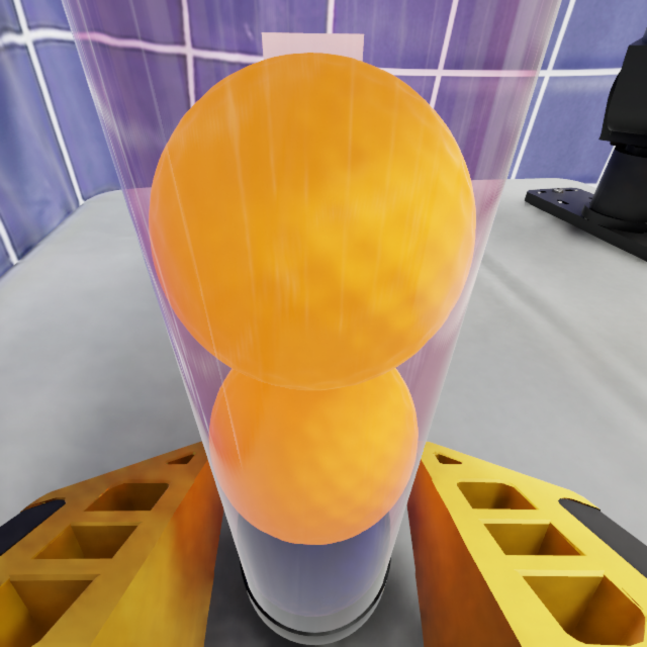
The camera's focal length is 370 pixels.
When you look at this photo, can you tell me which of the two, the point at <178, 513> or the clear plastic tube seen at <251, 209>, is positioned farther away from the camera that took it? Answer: The point at <178, 513>.
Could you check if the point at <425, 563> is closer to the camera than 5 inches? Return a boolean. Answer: True
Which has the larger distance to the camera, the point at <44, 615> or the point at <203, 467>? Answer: The point at <203, 467>.
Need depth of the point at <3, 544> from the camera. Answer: 2.0 inches.
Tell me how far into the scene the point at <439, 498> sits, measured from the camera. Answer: 2.6 inches.
